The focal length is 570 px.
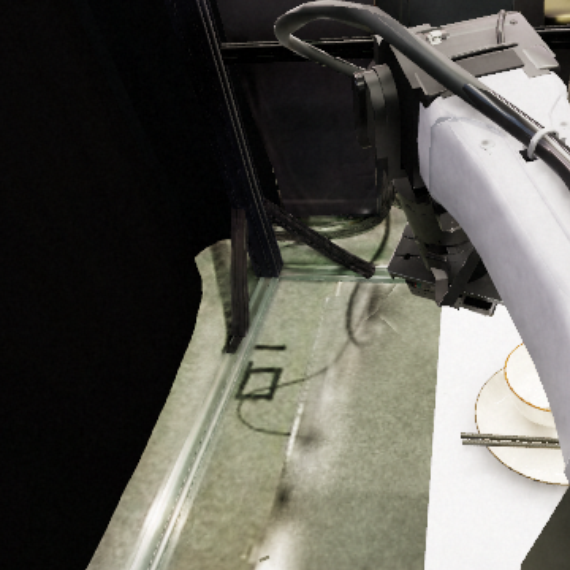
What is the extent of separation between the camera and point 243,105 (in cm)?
196.3

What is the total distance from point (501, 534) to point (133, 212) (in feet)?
3.955

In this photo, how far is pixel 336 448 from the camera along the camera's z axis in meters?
1.442

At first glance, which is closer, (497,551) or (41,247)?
(497,551)

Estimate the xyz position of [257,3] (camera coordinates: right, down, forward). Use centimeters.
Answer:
(-6.7, -79.5, 174.1)

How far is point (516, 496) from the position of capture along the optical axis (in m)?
0.600

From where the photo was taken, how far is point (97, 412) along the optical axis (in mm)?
1306

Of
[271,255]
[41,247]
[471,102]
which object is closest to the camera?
[471,102]

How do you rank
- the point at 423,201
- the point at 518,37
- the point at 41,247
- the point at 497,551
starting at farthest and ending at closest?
the point at 41,247 → the point at 497,551 → the point at 423,201 → the point at 518,37

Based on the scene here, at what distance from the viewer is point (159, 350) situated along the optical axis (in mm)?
1533

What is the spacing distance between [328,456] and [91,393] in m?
0.580

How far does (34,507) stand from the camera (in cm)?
113.2

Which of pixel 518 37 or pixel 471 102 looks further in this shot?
pixel 518 37

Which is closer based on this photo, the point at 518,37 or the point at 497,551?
the point at 518,37

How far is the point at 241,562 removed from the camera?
4.167ft

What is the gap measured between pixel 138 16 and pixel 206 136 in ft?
1.219

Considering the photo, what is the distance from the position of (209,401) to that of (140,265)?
1.405 ft

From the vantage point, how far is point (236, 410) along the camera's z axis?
162.1 centimetres

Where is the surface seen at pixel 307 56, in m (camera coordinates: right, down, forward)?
(0.018, -0.153, 0.404)

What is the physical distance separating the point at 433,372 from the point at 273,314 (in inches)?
23.14

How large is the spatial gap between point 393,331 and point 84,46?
1.086 meters

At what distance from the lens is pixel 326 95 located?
1.871 meters

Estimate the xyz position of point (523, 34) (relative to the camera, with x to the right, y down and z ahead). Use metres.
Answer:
(0.111, -0.115, 0.262)
